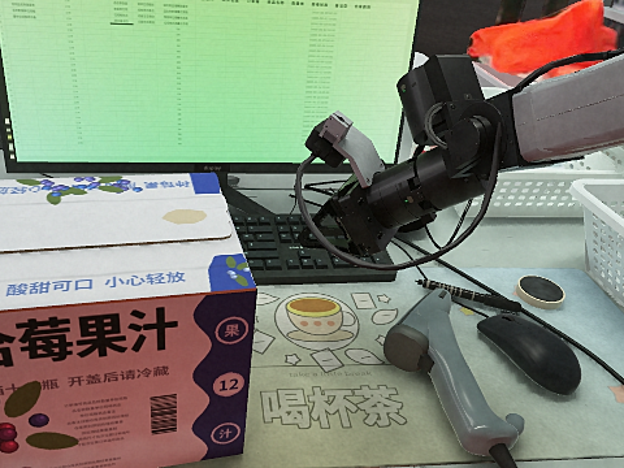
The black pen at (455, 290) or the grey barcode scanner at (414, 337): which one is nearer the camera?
The grey barcode scanner
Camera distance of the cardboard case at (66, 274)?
398 millimeters
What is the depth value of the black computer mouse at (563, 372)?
621 millimeters
